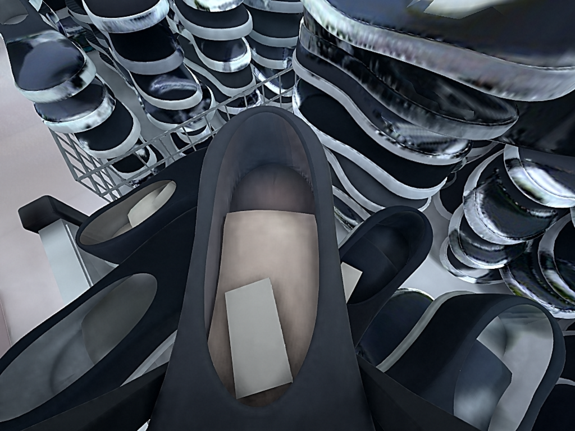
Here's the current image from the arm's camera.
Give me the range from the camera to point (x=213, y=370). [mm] Looks like 60mm.
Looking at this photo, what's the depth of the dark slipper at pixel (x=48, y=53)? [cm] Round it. Its depth is about 27cm.
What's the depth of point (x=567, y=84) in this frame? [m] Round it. It's 0.13m away.
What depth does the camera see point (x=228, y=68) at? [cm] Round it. 37cm, roughly.
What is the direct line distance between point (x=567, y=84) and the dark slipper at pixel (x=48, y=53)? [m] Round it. approx 0.50m
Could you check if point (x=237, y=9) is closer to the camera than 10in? No.
